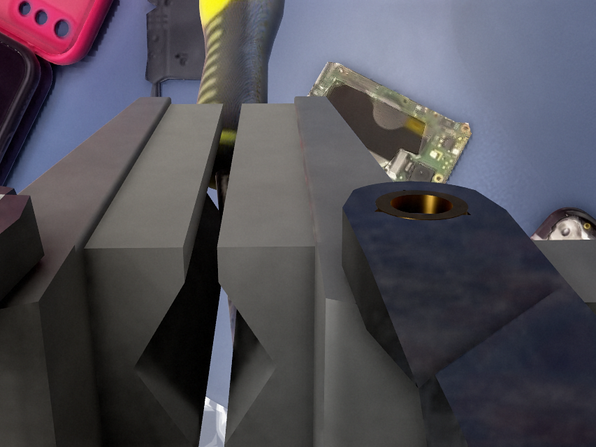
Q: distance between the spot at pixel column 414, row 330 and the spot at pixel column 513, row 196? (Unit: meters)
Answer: roughly 0.275m
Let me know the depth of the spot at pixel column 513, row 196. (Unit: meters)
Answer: roughly 0.301m
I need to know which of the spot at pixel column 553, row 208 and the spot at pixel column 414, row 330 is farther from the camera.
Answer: the spot at pixel column 553, row 208
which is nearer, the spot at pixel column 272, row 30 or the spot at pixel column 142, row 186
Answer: the spot at pixel column 142, row 186
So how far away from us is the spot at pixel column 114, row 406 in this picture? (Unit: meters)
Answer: roughly 0.064m
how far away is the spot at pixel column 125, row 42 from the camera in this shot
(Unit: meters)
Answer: roughly 0.333m
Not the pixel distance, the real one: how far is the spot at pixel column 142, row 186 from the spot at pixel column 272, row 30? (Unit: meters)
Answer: roughly 0.076m
